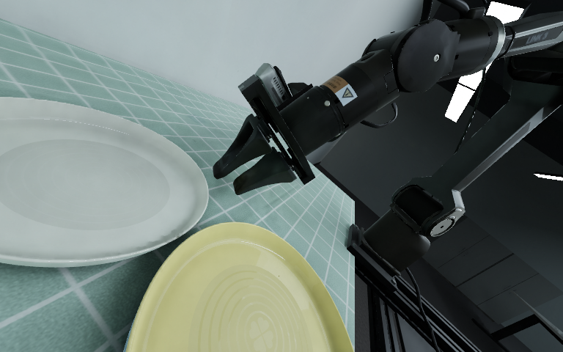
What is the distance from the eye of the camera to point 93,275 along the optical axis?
0.403ft

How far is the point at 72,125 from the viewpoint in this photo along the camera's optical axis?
0.642ft

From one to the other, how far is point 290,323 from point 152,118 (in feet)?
1.122

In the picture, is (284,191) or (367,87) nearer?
(367,87)

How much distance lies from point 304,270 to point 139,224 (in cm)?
17.4

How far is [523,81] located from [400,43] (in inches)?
10.59

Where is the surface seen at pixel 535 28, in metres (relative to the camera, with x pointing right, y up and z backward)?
(0.267, 0.155, -0.200)

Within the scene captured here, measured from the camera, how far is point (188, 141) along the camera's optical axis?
0.321m

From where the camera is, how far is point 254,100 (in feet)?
0.569

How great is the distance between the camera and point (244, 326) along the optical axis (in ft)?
0.467

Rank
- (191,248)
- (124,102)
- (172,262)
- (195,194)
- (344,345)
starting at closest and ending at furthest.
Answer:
(172,262)
(191,248)
(344,345)
(195,194)
(124,102)

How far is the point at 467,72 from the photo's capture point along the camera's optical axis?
0.685ft

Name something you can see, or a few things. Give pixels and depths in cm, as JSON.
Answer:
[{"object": "white plate", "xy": [79, 218], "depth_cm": 13.9}]

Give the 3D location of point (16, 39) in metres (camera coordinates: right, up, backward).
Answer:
(-0.348, 0.178, -0.249)

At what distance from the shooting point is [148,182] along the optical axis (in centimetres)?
20.0

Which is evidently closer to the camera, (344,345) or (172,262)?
(172,262)

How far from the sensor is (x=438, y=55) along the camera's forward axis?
17.6 centimetres

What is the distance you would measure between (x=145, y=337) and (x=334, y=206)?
49.7 centimetres
